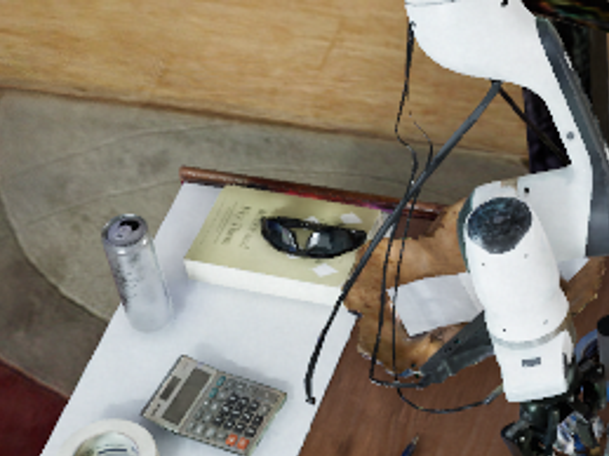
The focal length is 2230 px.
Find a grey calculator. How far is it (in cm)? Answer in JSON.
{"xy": [203, 417], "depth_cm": 257.2}
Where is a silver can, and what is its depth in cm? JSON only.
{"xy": [130, 266], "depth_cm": 259.0}
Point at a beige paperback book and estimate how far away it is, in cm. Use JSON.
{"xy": [224, 257], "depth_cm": 271.0}
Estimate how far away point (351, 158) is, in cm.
342.6
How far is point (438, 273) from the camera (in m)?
2.678
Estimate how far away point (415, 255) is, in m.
2.677
